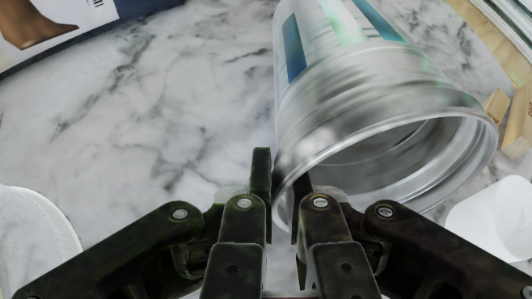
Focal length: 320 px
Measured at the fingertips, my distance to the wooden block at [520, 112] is 209 mm.
